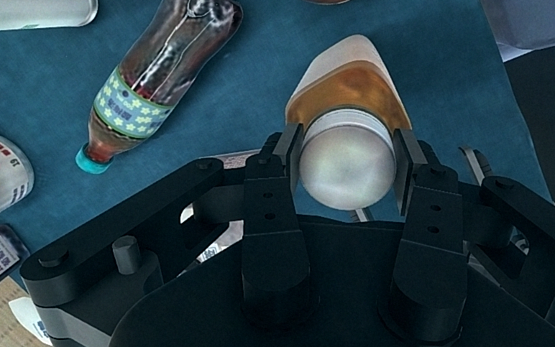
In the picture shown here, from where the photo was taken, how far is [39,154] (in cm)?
44.2

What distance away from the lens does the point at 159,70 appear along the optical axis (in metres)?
0.30

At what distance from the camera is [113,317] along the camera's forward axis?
0.238 ft

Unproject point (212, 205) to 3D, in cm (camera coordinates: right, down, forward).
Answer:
(-2.1, 1.0, 11.4)

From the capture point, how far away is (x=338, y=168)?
0.14 m

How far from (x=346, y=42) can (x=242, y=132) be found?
16.7 centimetres

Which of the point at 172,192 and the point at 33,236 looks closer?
the point at 172,192

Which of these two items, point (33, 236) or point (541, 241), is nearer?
point (541, 241)

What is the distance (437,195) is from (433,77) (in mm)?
274

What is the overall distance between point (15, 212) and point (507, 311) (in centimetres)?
58.3

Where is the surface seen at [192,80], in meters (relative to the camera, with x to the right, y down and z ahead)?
(-0.079, -0.089, 0.325)

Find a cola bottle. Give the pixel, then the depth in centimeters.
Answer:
(189,44), 28.6 centimeters

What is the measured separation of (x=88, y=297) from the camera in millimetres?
77

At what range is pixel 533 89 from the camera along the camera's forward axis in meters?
0.45

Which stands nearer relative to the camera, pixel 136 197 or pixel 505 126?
pixel 136 197

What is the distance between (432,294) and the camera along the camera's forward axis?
54 mm

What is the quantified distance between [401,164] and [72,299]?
10.6 cm

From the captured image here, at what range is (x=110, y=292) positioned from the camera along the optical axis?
0.08 metres
